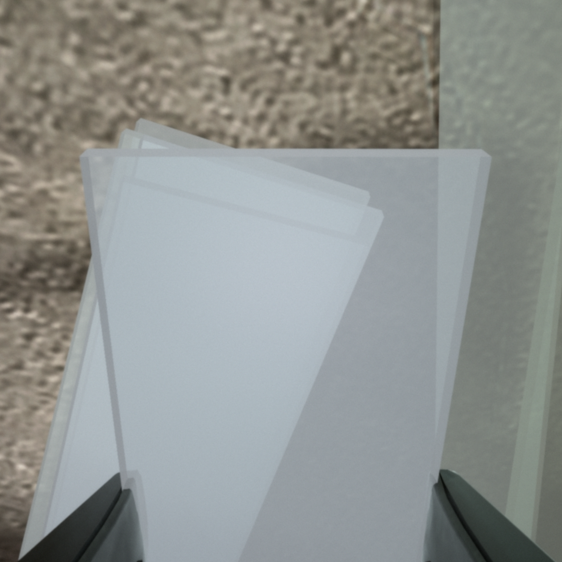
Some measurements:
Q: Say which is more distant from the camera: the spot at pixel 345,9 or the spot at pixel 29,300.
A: the spot at pixel 29,300
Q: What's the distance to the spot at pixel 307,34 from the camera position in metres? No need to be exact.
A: approximately 0.10 m
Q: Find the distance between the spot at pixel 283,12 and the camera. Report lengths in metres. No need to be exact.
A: approximately 0.10 m
